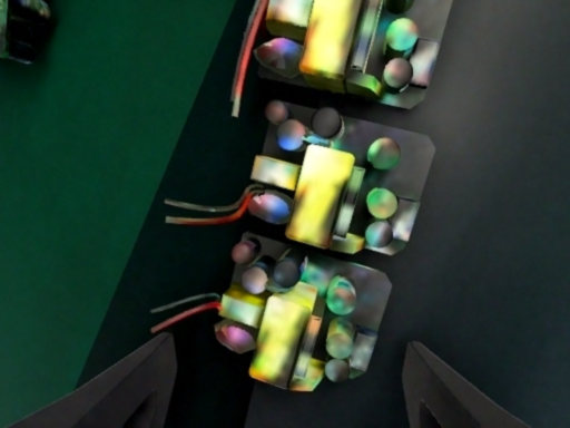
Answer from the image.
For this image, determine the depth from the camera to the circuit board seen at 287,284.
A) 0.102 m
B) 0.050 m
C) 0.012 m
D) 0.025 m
A)
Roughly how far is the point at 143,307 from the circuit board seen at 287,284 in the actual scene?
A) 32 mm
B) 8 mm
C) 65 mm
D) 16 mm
C)
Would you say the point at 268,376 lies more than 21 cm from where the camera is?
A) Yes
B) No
B)
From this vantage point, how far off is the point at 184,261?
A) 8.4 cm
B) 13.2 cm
B)
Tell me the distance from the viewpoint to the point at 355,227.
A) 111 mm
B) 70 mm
A)
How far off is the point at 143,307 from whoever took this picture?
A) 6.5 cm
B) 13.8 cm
B)
